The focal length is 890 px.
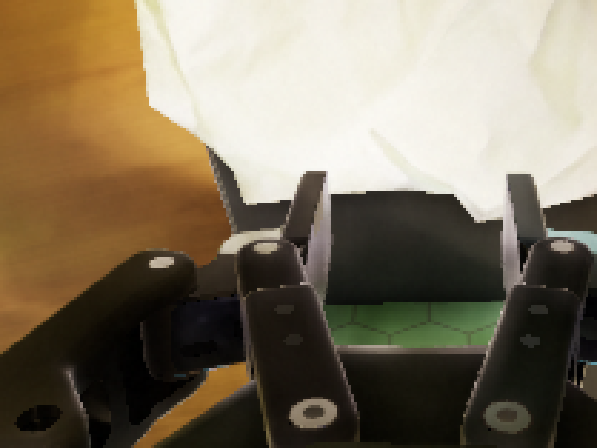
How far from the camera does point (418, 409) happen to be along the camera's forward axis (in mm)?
130

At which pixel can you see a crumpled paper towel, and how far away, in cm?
[389,47], 29.0 cm

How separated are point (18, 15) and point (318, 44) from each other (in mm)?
809

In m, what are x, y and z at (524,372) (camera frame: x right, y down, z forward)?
(0.032, 0.021, 0.125)

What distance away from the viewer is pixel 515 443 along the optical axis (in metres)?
0.113

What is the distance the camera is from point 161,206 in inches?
43.62

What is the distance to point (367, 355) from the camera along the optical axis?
0.473 ft

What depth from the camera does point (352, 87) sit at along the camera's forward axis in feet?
0.977

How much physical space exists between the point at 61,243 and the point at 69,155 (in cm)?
12.1

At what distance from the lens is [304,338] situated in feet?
0.450

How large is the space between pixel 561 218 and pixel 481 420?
0.730 feet

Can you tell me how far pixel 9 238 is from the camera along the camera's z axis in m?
1.156

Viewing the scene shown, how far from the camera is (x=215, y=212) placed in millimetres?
1102

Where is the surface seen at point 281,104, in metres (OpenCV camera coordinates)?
(-0.005, -0.041, 0.307)
